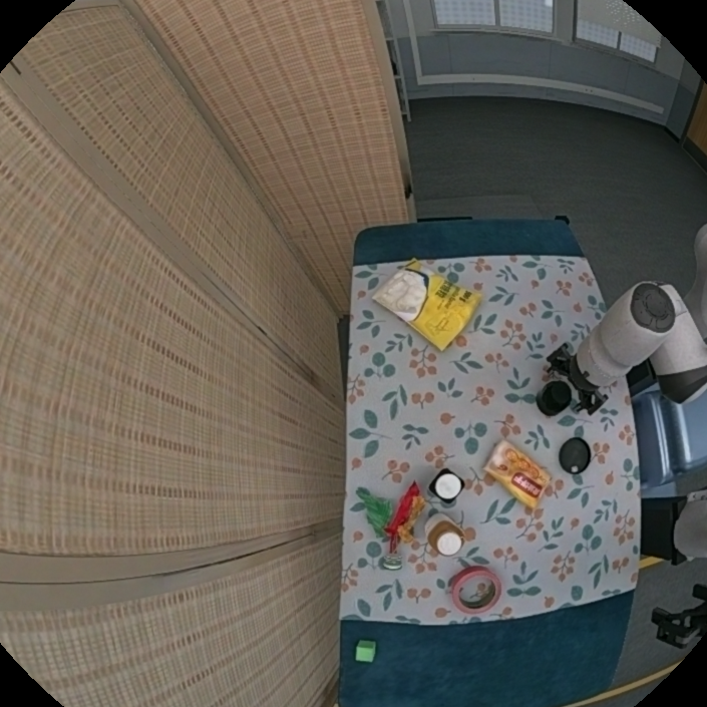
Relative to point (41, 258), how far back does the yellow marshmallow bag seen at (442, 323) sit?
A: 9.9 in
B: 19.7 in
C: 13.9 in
B
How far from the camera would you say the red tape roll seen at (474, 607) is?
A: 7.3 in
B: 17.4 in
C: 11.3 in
B
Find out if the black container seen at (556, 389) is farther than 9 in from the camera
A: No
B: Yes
B
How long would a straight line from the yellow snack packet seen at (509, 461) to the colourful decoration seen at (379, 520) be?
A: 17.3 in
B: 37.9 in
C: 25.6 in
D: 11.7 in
D
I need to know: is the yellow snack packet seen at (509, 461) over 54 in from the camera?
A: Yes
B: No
B
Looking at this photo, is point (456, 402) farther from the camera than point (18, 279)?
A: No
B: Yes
B
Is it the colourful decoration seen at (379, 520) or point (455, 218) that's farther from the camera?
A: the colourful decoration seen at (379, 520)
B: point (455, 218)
B
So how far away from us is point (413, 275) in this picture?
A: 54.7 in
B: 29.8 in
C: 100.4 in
B
